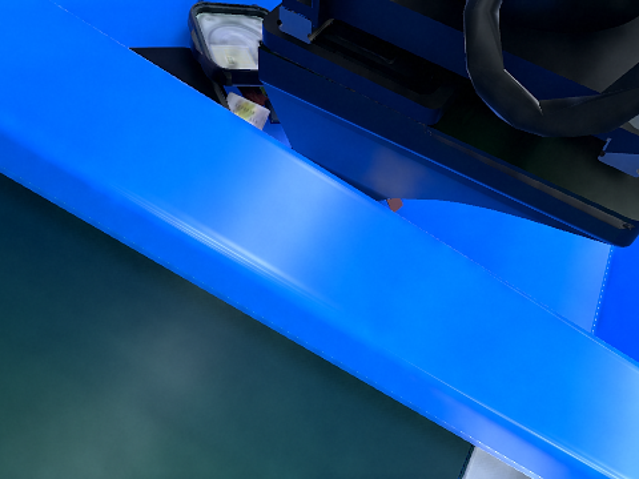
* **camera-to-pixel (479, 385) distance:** 4.5 inches
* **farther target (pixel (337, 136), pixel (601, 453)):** Pixel (337, 136)
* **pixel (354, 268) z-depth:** 4.6 inches
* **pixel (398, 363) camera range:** 4.5 inches
